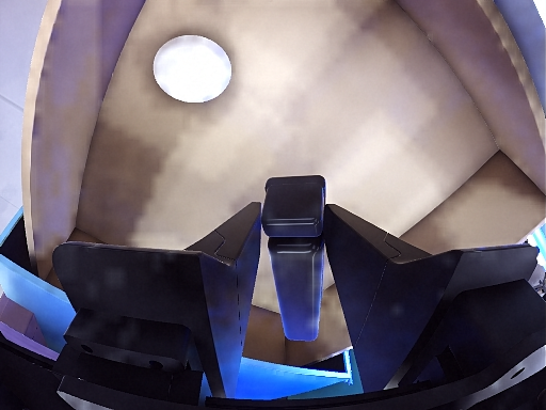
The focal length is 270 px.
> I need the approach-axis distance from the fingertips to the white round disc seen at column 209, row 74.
83mm.
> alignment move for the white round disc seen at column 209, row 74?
Left 46mm / up 58mm.
